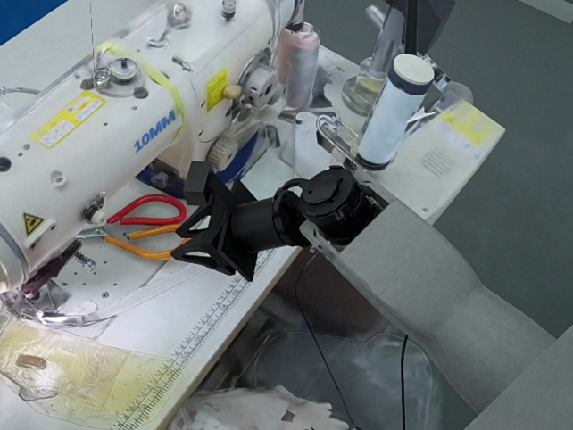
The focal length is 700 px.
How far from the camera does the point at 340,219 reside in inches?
27.71

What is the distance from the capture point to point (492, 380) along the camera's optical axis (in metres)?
0.642

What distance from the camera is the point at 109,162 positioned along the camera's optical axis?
0.689 metres

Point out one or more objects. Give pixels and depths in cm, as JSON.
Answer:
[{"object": "white sewing machine", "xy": [37, 213], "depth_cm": 63.4}, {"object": "metal plate", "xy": [51, 291], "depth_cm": 83.3}]

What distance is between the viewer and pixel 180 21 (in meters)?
0.786

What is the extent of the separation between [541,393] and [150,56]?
0.570 metres

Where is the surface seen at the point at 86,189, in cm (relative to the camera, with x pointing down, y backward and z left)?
(-2.4, -67.2, 19.2)

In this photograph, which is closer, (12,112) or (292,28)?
(12,112)

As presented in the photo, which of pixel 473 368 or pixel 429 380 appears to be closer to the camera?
pixel 473 368

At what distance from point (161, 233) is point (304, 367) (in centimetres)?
63.7

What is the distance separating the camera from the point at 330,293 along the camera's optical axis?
140.5cm

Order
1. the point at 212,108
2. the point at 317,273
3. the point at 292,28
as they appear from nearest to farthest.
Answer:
the point at 212,108, the point at 292,28, the point at 317,273

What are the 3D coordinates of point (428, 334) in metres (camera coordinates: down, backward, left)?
(0.114, -0.669, -0.135)

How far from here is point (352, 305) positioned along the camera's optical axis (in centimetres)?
142.0

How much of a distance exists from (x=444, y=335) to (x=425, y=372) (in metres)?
0.946

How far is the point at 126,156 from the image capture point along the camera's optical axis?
705 mm

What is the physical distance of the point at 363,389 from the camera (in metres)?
1.435

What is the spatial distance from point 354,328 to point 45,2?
2.994 ft
